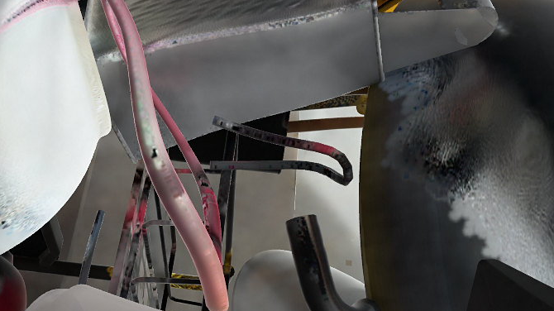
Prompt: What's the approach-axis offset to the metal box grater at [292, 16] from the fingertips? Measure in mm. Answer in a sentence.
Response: In the pointing direction, the distance still to close between the jaws and the metal box grater at [292, 16] is 161 mm.

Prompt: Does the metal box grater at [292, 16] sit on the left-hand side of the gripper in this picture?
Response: nope

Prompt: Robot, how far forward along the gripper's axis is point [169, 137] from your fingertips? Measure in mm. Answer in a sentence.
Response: Along the gripper's pointing direction, point [169, 137] lies ahead of the fingertips by 172 mm.

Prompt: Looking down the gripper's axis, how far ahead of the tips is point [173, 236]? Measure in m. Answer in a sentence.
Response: Along where the gripper points, the separation between its tips and point [173, 236] is 0.301 m.

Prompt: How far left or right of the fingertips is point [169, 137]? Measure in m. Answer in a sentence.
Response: Relative to the jaws, the side-to-side position of point [169, 137] is 0.023 m to the left.

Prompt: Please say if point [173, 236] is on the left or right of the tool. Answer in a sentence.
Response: Aligning the TCP with point [173, 236] requires a shift to the left.

